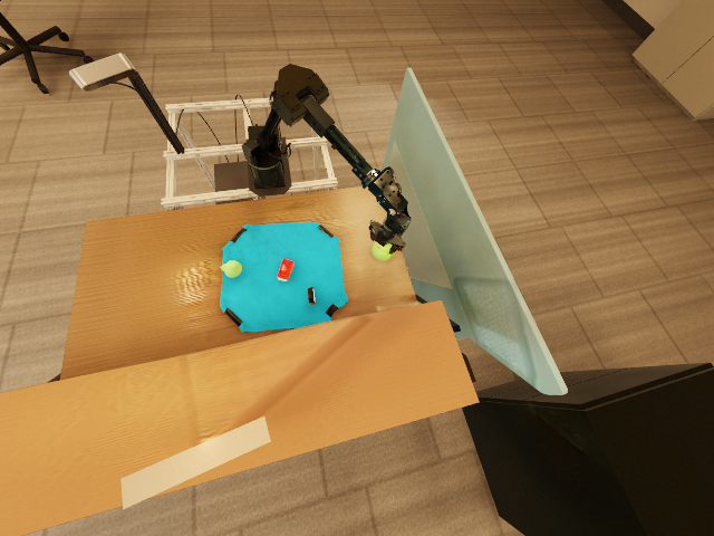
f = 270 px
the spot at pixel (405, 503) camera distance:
111.1 cm
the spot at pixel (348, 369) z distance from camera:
50.0 cm
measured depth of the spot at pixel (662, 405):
67.4 cm
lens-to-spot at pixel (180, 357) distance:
48.1 cm
